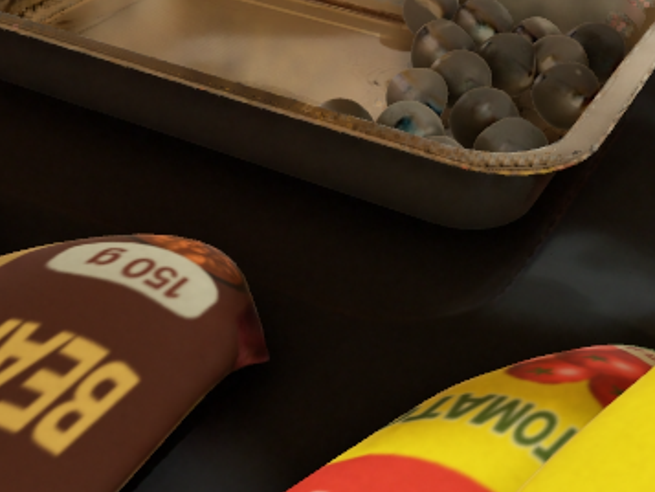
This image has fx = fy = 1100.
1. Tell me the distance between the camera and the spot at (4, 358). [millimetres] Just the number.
307
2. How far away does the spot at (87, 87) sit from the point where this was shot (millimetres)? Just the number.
466
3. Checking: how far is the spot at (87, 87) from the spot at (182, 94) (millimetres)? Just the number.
54
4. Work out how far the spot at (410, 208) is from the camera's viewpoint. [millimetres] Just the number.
418
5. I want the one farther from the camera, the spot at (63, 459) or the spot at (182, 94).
spot at (182, 94)
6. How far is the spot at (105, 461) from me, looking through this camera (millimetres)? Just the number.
290
